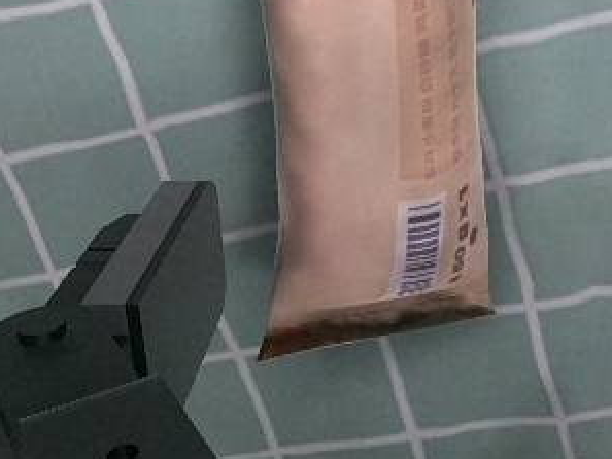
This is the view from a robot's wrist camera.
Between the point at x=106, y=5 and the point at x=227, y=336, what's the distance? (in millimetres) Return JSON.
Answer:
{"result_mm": 108}
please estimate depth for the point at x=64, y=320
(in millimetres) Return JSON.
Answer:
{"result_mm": 110}
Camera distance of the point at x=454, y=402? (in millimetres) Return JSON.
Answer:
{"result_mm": 312}
